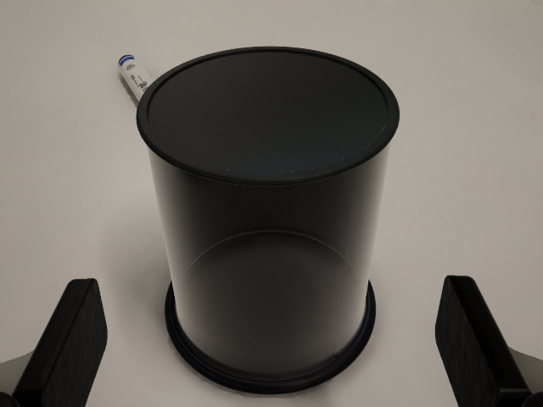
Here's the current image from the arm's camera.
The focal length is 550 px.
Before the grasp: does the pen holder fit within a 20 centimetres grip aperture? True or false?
true

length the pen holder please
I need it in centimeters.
12.9 centimetres.

